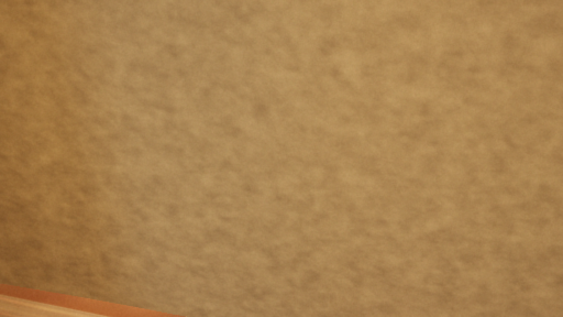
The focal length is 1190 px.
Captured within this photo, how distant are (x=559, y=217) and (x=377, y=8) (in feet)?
0.296

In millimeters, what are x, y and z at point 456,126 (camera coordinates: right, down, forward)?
(50, -9, 336)

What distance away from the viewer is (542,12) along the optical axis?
0.300 meters

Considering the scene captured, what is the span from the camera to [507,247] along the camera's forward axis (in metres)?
0.368

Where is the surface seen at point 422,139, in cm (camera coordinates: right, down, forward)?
(4.1, -0.6, 34.3)

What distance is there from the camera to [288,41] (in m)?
0.328

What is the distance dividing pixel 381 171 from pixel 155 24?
0.080 metres

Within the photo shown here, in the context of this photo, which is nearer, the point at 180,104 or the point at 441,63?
the point at 441,63

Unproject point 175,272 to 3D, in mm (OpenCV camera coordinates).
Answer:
(-38, 40, 421)

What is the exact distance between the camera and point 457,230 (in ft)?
1.207

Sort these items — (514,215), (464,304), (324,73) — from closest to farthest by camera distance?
(324,73), (514,215), (464,304)

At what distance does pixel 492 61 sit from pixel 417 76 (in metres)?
0.022

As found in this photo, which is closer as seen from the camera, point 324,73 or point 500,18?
point 500,18

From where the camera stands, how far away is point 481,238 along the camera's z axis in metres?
0.368

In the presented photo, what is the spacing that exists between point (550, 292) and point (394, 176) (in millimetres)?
67

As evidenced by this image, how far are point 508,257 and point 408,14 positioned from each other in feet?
0.323

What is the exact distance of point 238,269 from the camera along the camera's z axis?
41.1 cm

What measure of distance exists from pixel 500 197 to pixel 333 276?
7.3 cm

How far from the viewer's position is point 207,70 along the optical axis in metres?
0.344

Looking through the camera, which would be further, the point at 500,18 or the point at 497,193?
the point at 497,193

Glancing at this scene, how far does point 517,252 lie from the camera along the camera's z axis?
0.369m

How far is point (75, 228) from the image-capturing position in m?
0.416

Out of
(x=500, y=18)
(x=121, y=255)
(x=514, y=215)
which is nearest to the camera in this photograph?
(x=500, y=18)
